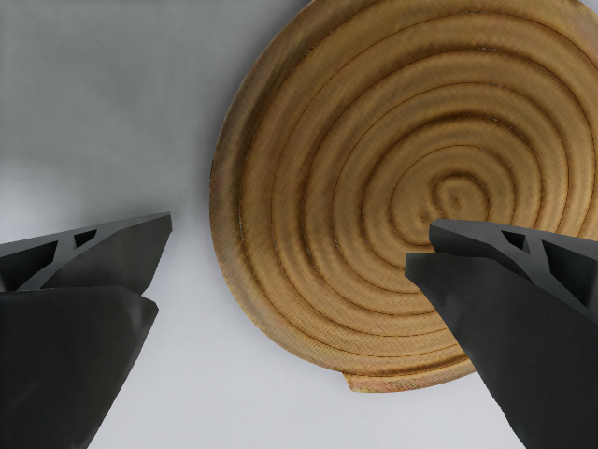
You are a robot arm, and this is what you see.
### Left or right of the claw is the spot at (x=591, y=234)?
right

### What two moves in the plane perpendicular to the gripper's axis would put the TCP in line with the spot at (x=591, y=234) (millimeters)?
right by 84, down by 10

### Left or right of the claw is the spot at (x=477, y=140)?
right

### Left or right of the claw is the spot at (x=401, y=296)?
right

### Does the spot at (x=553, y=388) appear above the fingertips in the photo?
no

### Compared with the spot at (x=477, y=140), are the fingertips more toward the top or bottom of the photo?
bottom

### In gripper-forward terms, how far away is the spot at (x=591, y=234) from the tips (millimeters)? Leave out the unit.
30

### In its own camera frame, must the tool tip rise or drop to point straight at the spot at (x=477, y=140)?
up

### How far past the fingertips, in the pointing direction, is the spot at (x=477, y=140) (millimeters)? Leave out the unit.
23

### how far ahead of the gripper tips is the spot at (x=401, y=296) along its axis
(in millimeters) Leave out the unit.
20

